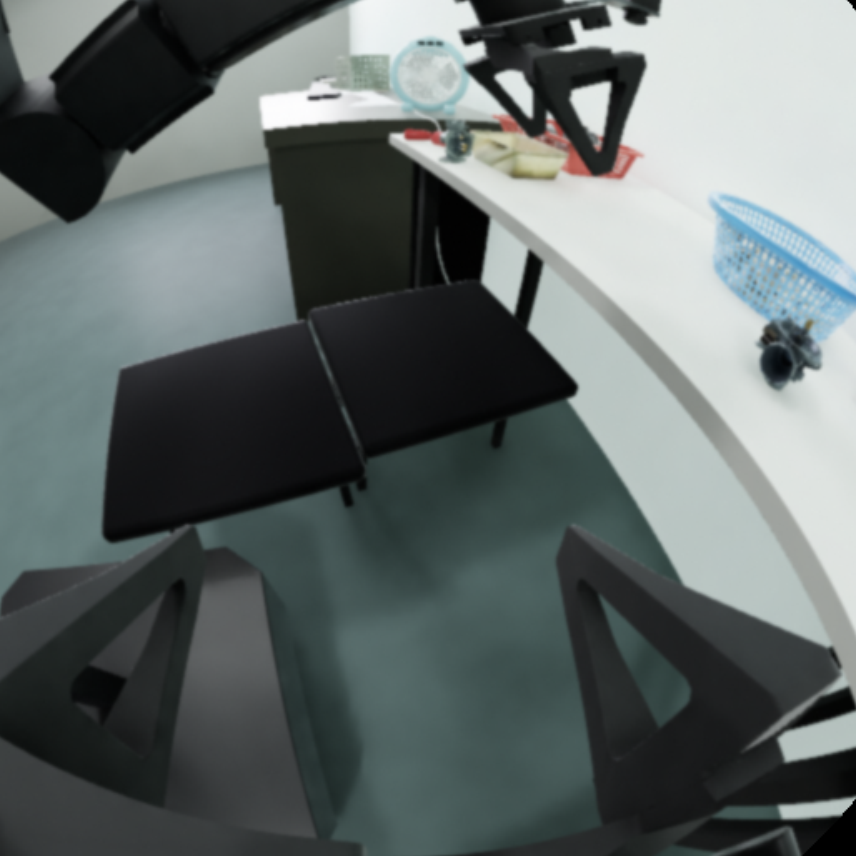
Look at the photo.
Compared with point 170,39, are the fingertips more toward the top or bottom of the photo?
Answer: Bottom
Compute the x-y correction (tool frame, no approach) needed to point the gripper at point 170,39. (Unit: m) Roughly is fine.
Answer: Left: 0.12m; up: 0.20m
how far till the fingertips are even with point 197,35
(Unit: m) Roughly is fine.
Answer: ~0.15m
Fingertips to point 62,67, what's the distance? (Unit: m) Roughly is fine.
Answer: ~0.31m
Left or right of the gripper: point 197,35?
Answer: Left
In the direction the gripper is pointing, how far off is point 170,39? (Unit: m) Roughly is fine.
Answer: ~0.15m
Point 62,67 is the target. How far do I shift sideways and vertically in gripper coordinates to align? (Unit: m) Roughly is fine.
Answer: Left: 0.19m; up: 0.20m
